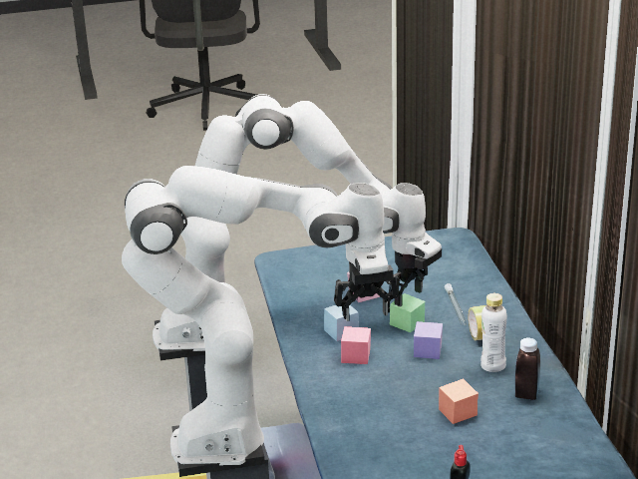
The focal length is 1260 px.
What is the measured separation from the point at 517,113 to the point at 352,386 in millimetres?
996

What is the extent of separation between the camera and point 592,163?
11.732ft

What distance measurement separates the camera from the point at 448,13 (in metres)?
3.780

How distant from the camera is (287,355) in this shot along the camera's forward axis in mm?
3389

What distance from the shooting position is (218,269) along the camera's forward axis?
3342mm

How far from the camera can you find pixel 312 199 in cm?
284.5

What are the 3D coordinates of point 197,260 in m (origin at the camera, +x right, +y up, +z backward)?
(-0.315, -0.056, -3.283)

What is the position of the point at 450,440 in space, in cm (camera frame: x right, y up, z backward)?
(31.6, -48.4, -304.3)

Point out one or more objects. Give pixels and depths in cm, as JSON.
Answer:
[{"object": "purple cube", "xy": [422, 344], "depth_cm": 333.6}, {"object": "dark juice bottle", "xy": [522, 390], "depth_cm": 316.9}, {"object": "orange cube", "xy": [459, 402], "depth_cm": 307.4}, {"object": "white bottle", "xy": [493, 325], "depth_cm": 321.8}]

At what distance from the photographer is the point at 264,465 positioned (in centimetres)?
301.2

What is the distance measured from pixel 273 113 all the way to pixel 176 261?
56.3 cm

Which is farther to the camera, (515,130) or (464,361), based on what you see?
(515,130)

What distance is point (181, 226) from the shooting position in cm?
266.4

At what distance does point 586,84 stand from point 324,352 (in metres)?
1.034

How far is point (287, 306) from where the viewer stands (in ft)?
11.842

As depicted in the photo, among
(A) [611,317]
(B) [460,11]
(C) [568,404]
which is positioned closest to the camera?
(C) [568,404]

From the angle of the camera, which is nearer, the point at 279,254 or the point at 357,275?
the point at 357,275

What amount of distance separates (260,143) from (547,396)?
96.3 centimetres
